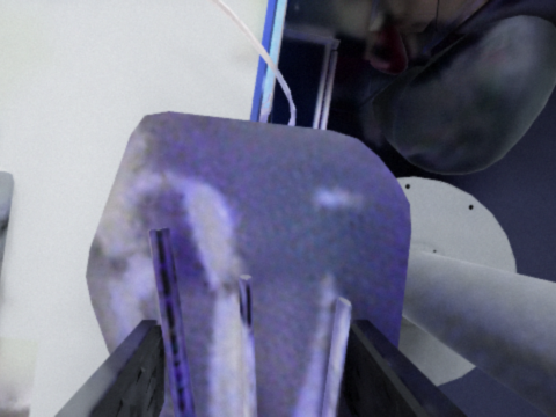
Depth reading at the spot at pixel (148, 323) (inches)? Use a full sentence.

The z-distance from the camera to the spot at pixel (148, 323) is 2.5 in.

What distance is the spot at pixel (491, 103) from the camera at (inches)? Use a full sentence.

Along the camera's viewing axis, the spot at pixel (491, 103) is 23.9 in out.

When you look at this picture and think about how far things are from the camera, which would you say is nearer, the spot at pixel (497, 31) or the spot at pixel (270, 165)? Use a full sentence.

Of the spot at pixel (497, 31) and the spot at pixel (270, 165), the camera is closer to the spot at pixel (270, 165).

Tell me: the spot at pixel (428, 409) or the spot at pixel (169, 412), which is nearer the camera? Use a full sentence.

From the camera's viewpoint, the closer of the spot at pixel (428, 409) and the spot at pixel (169, 412) is the spot at pixel (428, 409).

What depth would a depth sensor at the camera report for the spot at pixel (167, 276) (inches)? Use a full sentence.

The camera sees the spot at pixel (167, 276) at a depth of 2.4 in.

